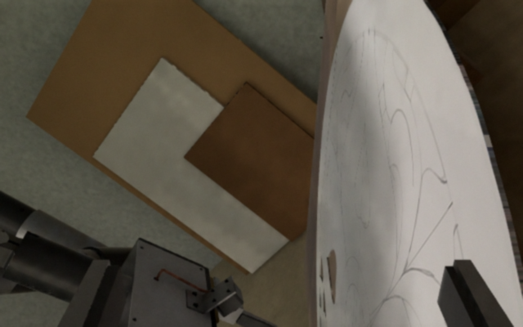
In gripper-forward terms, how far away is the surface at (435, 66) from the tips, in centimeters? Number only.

13.4

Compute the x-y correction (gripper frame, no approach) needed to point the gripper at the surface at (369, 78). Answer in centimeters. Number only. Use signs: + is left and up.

[-7.7, -3.8]

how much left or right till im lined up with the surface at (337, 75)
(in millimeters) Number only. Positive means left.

-77

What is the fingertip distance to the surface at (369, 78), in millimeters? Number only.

283

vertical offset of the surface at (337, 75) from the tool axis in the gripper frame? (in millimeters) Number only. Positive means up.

-89

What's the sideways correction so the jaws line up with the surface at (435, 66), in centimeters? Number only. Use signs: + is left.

-7.7

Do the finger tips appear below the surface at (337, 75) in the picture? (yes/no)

yes

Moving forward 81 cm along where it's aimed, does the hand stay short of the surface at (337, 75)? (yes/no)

no

